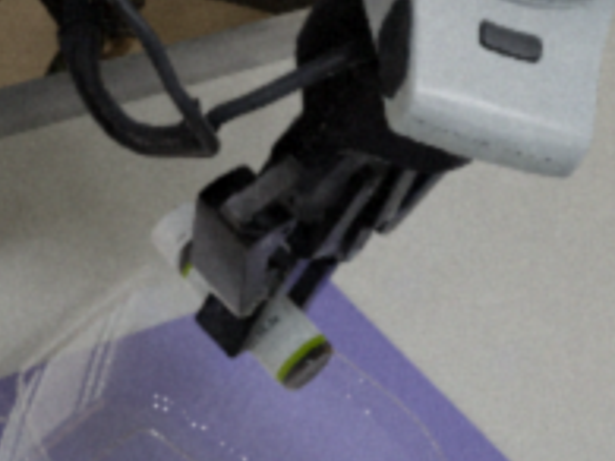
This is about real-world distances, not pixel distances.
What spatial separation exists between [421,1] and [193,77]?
1.729ft

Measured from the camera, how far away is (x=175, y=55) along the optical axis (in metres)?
1.56

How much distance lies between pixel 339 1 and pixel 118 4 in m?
0.09

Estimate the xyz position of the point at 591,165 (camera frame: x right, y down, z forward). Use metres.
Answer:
(0.144, -0.033, 1.676)

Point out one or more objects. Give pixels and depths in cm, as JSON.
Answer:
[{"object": "white bottle", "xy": [304, 342], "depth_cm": 119.2}]

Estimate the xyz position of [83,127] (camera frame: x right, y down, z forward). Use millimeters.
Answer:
(-99, -45, 1466)

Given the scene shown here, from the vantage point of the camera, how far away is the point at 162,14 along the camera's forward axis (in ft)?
10.05

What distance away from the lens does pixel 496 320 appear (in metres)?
1.52

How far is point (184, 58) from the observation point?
1563 mm

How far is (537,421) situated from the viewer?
1.47m

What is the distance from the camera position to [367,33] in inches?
42.55

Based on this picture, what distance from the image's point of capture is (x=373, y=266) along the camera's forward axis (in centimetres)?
150.0

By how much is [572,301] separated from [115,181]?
0.25 m

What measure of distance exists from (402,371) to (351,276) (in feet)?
0.21

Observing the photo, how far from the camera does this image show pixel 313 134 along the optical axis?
1107 millimetres
